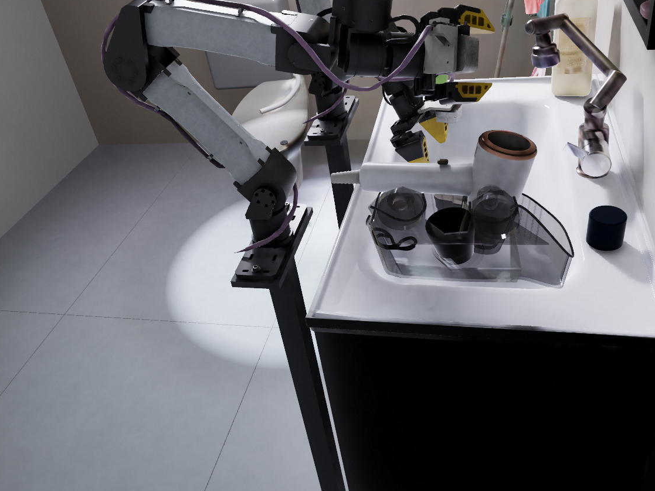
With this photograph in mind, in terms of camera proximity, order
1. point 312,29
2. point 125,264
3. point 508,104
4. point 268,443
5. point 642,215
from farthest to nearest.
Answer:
1. point 125,264
2. point 268,443
3. point 508,104
4. point 642,215
5. point 312,29

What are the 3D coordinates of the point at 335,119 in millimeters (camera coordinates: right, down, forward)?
(18, -277, 1350)

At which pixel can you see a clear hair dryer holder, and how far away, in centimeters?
(504, 252), 83.8 centimeters

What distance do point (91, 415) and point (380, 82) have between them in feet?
5.07

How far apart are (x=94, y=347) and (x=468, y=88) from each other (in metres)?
1.69

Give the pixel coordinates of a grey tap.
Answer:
(587, 152)

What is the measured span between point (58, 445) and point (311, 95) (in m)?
1.86

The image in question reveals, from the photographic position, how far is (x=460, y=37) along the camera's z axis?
2.389ft

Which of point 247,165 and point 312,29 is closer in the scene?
point 312,29

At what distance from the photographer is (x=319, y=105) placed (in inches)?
52.98

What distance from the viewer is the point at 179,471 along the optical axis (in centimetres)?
164.8

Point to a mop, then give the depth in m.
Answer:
(508, 20), 2.170 m

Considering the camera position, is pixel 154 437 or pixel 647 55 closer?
pixel 647 55

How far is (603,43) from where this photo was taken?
136.1cm

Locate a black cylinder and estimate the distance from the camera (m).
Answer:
[600,227], 0.895 m

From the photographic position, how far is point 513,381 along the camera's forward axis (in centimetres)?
87.9

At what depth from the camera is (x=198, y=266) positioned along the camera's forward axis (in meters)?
2.37

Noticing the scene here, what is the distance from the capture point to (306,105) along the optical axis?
8.043 ft

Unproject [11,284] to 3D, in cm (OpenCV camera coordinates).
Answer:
(-124.9, 15.4, 244.9)

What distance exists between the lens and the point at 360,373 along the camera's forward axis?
94.3 cm

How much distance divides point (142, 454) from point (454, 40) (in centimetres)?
143.9
